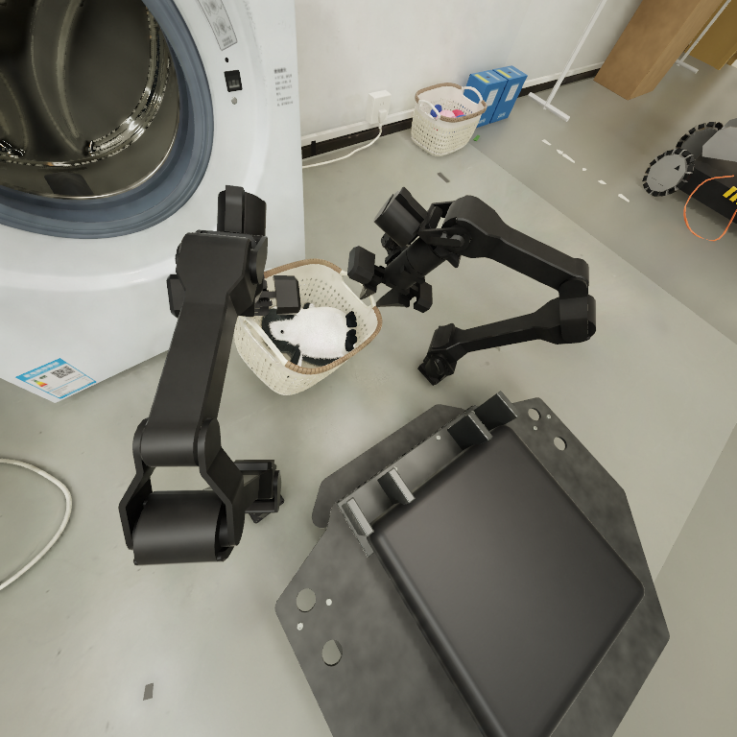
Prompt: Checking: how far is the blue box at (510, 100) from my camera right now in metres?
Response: 1.477 metres

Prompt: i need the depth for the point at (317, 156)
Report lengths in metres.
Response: 1.174 metres

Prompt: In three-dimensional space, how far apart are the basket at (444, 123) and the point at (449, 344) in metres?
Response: 1.037 metres

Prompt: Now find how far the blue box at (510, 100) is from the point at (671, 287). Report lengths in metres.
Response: 1.134 metres

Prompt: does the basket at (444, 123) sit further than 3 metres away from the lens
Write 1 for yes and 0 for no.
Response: 0

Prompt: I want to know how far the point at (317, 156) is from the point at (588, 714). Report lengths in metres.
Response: 1.569 metres

